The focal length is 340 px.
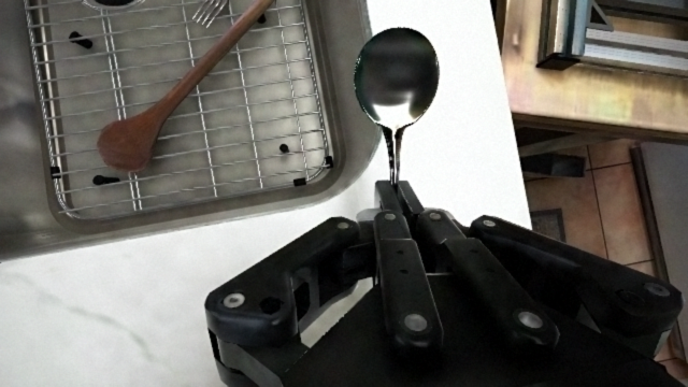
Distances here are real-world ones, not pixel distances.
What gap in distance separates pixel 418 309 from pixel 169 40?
1.744ft

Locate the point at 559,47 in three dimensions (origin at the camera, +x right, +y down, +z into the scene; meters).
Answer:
(0.264, -0.179, 0.419)

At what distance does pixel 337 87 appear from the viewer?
447 mm

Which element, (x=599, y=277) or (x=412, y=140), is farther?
(x=412, y=140)

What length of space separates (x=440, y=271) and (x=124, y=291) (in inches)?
8.35

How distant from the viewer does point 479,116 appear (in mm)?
238

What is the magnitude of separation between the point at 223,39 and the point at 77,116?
0.755 feet

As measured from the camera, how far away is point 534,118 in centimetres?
46.5

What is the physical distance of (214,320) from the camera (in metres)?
0.083

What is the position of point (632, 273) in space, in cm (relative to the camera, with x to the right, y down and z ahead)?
(8.2, 2.3, 9.8)

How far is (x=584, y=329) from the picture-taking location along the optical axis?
3.29 inches

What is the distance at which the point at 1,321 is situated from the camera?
0.219 metres

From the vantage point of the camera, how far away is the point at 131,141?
1.412ft

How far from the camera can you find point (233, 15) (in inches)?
17.55

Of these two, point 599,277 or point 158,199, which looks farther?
point 158,199

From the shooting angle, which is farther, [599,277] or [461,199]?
[461,199]

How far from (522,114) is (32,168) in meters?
0.631
